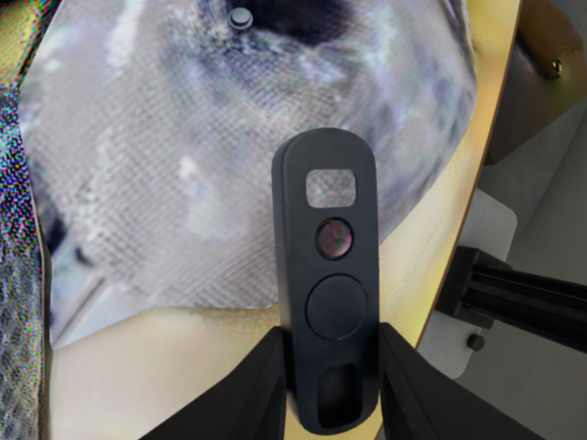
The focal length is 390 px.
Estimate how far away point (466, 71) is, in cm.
17.9
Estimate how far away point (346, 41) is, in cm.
15.9
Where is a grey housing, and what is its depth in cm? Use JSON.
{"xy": [320, 315], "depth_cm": 10.4}
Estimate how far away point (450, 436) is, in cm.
5.3
